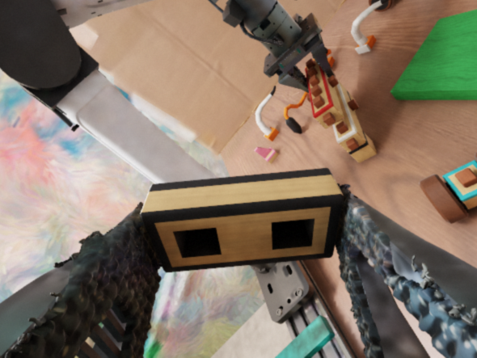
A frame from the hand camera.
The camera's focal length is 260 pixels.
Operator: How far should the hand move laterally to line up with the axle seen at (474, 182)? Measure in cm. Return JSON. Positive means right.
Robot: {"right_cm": 22.1}
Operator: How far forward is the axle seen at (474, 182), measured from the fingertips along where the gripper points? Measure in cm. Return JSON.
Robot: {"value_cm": 12.0}
